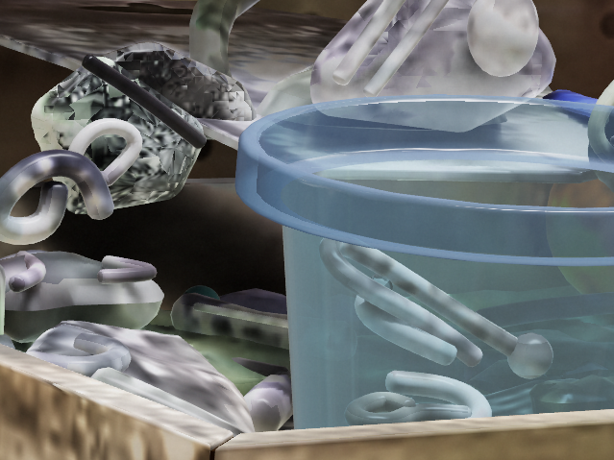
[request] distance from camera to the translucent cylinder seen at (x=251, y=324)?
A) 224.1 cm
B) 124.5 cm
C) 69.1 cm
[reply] C
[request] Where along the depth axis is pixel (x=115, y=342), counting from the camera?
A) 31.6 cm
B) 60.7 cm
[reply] B
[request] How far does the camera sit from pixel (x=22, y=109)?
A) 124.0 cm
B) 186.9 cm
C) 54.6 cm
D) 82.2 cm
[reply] D
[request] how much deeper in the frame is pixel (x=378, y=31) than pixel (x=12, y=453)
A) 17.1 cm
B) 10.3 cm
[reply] B
